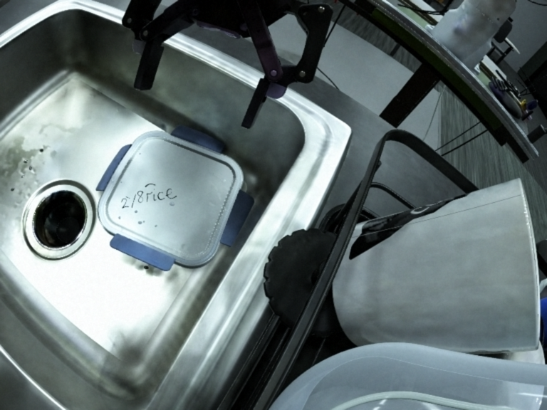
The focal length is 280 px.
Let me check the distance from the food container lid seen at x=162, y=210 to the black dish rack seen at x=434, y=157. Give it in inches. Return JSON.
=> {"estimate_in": 11.9}
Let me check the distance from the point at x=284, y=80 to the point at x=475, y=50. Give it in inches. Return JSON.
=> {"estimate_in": 24.9}
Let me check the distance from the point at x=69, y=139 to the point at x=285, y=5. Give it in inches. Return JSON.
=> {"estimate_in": 14.9}
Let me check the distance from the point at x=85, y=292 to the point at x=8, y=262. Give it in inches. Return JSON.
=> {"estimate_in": 5.0}
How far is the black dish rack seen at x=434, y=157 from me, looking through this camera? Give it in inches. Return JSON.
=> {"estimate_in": 6.3}
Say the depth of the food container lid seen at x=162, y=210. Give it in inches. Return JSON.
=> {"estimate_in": 13.2}
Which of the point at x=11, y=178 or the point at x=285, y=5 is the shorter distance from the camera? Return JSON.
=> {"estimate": "point at x=285, y=5"}
